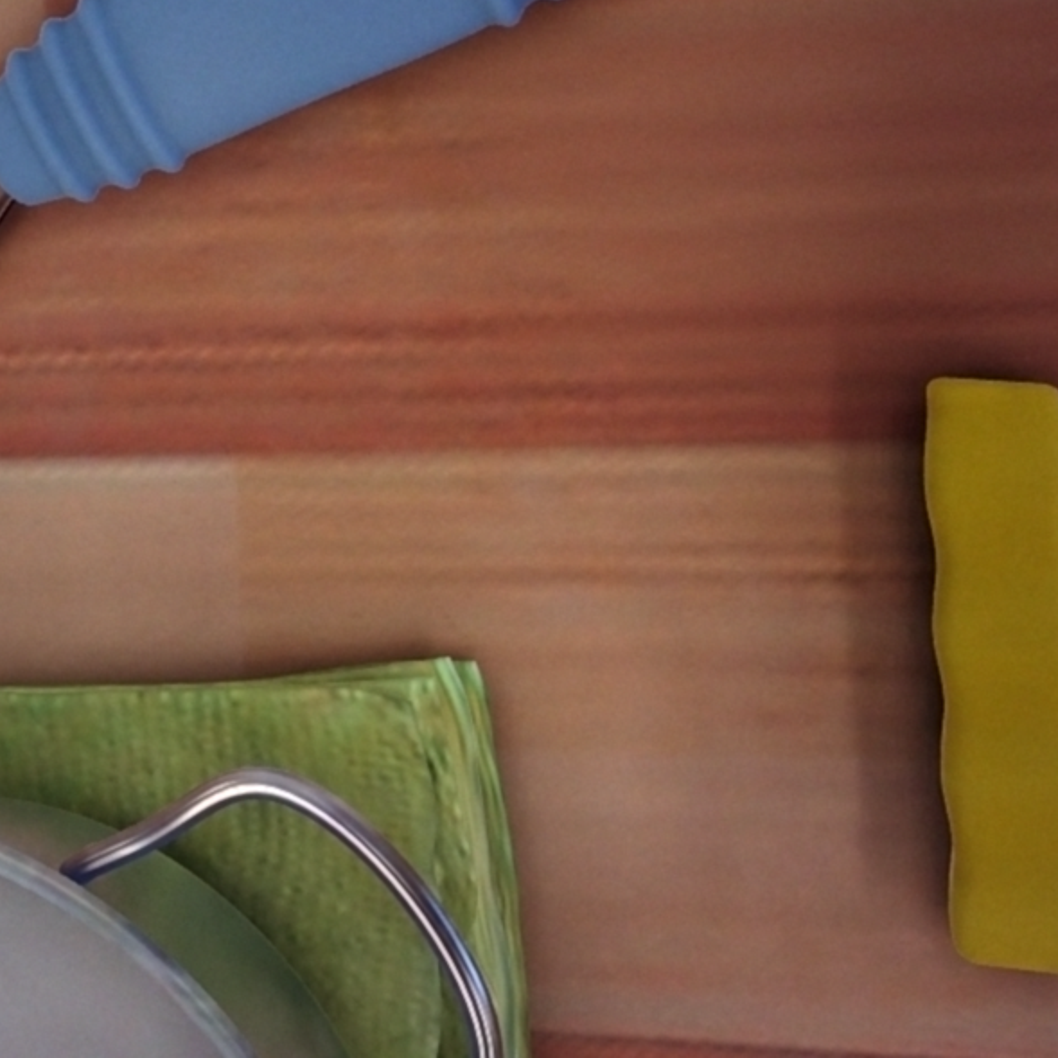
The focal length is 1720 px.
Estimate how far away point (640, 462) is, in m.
0.169
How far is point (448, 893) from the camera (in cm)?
16.9
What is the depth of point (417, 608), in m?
0.175
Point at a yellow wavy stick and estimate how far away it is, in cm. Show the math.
Pixel: (1006, 812)
Opposite edges: (995, 381), (1027, 969)
Apparent span = sqrt((1027 - 995)**2 + (969 - 381)**2) = 589 px
Real span ~ 5.2 cm
Depth = focal length * real span / apparent span = 1720 * 5.2 / 589 = 15.2 cm
